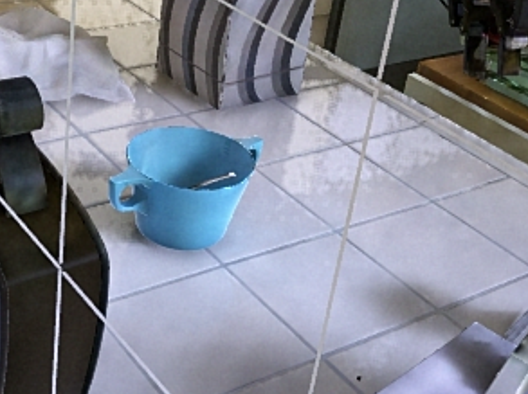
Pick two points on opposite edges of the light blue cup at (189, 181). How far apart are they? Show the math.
Physical size ≈ 9.2 cm
Edge pixels: (126, 152), (237, 204)
Size in pixels = sqrt((237 - 126)^2 + (204 - 152)^2) = 123 px
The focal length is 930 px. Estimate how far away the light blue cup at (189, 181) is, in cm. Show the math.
Distance from the camera = focal length * physical size / size in pixels = 930 * 9.2 / 123 = 69.6 cm
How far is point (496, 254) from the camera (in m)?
0.743
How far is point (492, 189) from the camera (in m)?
0.837
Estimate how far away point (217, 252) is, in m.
0.704
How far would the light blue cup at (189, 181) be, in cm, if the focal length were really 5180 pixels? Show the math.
Distance from the camera = focal length * physical size / size in pixels = 5180 * 9.2 / 123 = 387.4 cm
